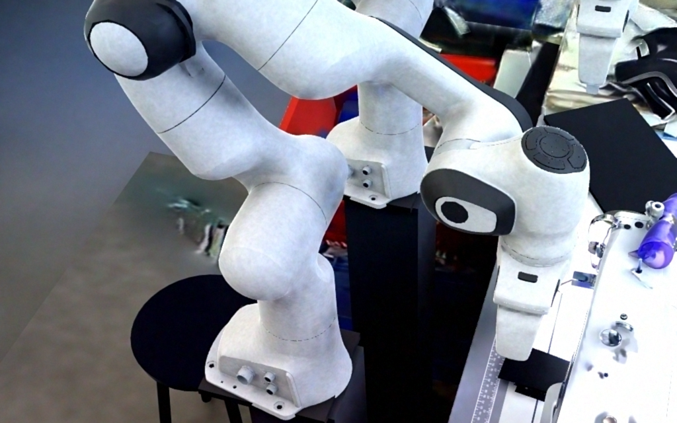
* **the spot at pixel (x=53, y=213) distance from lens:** 9 feet
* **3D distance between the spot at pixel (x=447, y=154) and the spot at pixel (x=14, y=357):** 6 feet
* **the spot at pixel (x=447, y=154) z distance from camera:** 4 feet
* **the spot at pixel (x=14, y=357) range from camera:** 8 feet
